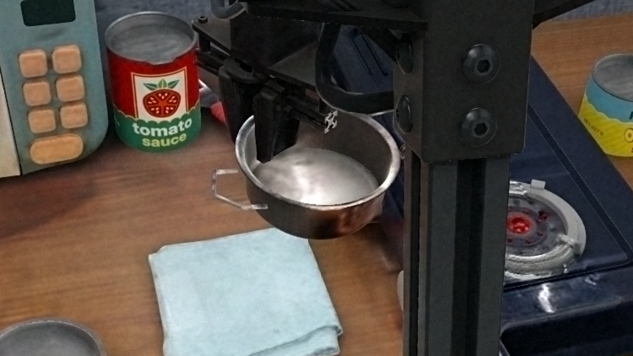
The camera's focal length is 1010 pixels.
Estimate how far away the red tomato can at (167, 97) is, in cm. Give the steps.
True size: about 6.0 cm
Edges: (112, 100), (198, 96)
Size in the image = sqrt((198 - 112)^2 + (100 - 96)^2) = 86 px
Distance from the camera = focal length * true size / size in the image = 1010 * 6.0 / 86 = 70.5 cm
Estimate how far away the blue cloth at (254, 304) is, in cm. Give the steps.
True size: about 10.3 cm
Edges: (161, 320), (327, 292)
Size in the image = sqrt((327 - 161)^2 + (320 - 292)^2) = 168 px
Distance from the camera = focal length * true size / size in the image = 1010 * 10.3 / 168 = 61.9 cm
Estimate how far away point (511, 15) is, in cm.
21.3
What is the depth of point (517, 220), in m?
0.63
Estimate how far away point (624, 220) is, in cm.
64.8
